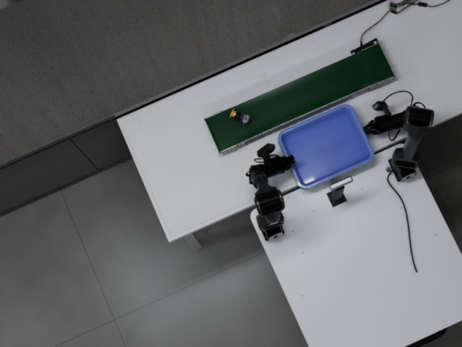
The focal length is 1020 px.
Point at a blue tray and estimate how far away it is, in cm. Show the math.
Pixel: (317, 153)
Edges: (313, 117), (338, 175)
Size in the image = √((338 − 313)² + (175 − 117)²) = 63 px
Real size ≈ 25.2 cm
Distance = focal length × real size ÷ size in the image = 1020 × 25.2 ÷ 63 = 408.0 cm
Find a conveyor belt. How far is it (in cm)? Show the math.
Pixel: (224, 134)
Edges: (292, 80), (307, 115)
Size in the image = √((307 − 292)² + (115 − 80)²) = 38 px
Real size ≈ 14.9 cm
Distance = focal length × real size ÷ size in the image = 1020 × 14.9 ÷ 38 = 399.9 cm
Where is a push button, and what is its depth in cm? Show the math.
Pixel: (246, 119)
Edges: (231, 112), (248, 120)
Size in the image = √((248 − 231)² + (120 − 112)²) = 19 px
Real size ≈ 7.6 cm
Distance = focal length × real size ÷ size in the image = 1020 × 7.6 ÷ 19 = 408.0 cm
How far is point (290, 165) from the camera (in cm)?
392.7
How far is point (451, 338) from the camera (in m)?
4.612
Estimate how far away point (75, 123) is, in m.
4.030
